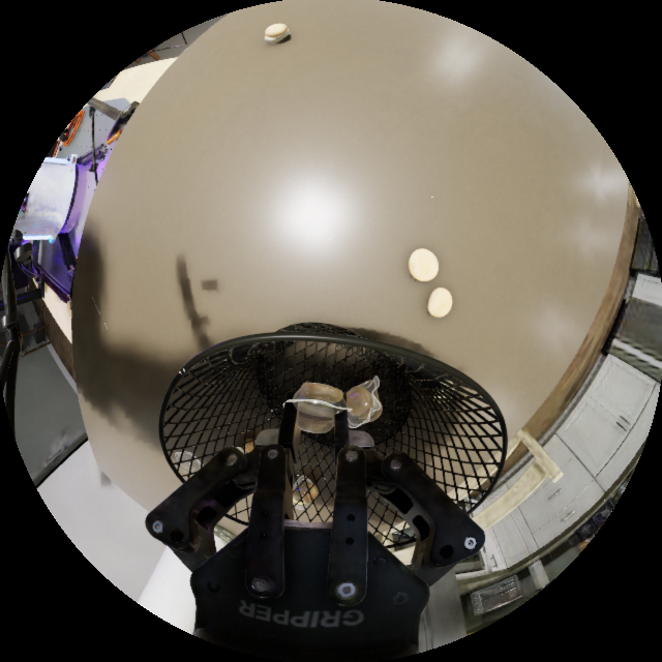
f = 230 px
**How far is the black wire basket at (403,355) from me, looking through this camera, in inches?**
about 2.9 inches

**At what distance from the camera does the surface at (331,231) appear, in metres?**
about 0.161 metres

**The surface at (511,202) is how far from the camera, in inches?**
about 5.4 inches

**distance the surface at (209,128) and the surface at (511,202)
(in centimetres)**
about 28.5 centimetres

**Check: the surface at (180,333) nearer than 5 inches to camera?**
no

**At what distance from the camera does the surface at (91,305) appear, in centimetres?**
about 19.7 centimetres

